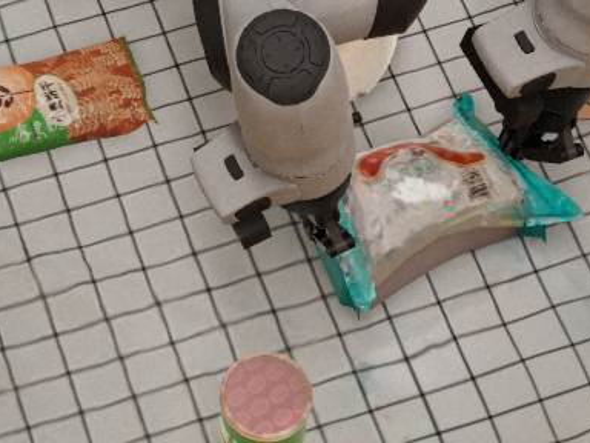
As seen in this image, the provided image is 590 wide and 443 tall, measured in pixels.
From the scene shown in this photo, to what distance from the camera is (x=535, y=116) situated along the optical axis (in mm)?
1572

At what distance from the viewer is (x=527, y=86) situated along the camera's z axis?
1.55m

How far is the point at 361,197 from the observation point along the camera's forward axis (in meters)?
1.68

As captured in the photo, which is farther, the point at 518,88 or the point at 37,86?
the point at 37,86

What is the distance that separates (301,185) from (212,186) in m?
0.07

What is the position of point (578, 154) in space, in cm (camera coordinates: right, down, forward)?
(24.7, -5.8, 164.9)

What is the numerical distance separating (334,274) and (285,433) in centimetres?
29.1

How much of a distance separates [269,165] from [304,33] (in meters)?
0.14

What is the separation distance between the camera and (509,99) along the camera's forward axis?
1.56 m

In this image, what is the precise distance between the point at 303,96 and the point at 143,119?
1.351 ft

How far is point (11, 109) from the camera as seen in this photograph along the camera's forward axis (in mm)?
1724

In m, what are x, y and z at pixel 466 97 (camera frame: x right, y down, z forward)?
(0.161, -0.116, 1.779)

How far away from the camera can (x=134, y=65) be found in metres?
1.78

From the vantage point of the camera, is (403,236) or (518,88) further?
(403,236)

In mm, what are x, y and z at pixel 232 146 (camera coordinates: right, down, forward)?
(-49, -59, 1504)

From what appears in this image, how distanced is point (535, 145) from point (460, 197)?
0.269ft

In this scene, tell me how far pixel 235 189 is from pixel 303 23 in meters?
0.18

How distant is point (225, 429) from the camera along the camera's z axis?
145.2 centimetres

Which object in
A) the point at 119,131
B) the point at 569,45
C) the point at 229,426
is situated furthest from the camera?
the point at 119,131

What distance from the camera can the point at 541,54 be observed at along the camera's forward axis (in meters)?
1.54

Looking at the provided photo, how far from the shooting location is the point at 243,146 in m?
1.50

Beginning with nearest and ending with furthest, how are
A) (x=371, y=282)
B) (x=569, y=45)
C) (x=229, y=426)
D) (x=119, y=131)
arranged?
1. (x=229, y=426)
2. (x=569, y=45)
3. (x=371, y=282)
4. (x=119, y=131)

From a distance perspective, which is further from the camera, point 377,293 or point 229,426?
point 377,293
